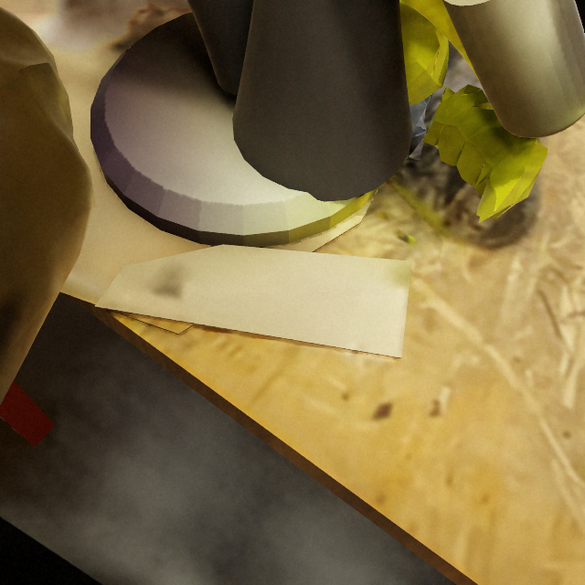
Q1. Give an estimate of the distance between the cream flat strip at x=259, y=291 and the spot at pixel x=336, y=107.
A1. 7.7 cm

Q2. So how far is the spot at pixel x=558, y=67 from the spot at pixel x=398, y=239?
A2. 10.5 cm

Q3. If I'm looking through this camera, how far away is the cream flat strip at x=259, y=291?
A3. 25.5 cm

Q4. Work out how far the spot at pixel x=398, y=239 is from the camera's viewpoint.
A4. 27.5 cm

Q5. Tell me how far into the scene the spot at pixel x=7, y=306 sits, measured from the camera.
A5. 9.2 cm

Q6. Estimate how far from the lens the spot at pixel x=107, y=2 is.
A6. 34.7 cm

